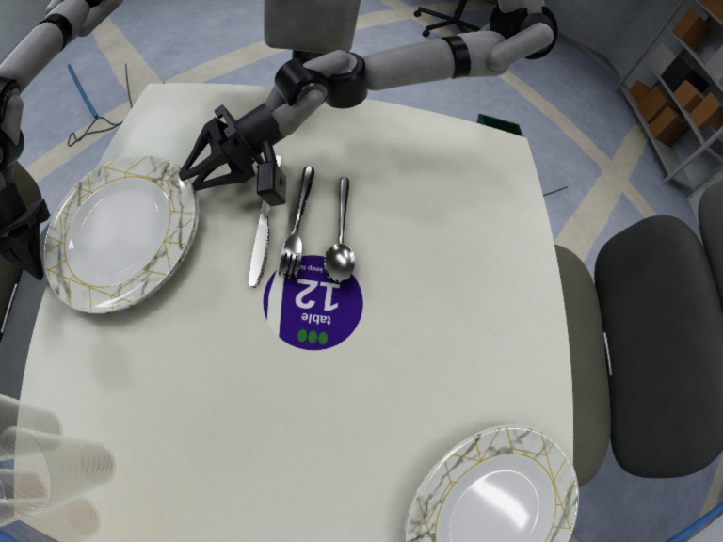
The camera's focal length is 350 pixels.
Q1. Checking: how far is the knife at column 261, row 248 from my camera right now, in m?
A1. 0.438 metres

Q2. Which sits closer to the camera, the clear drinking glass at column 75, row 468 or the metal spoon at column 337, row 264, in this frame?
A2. the clear drinking glass

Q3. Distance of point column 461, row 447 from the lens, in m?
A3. 0.358 metres

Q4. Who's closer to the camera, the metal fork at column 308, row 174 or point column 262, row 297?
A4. point column 262, row 297

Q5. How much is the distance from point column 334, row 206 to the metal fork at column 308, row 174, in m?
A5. 0.062 metres

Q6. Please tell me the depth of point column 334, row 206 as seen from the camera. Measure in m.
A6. 0.492 metres

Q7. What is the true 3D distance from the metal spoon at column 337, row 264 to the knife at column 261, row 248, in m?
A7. 0.101 metres

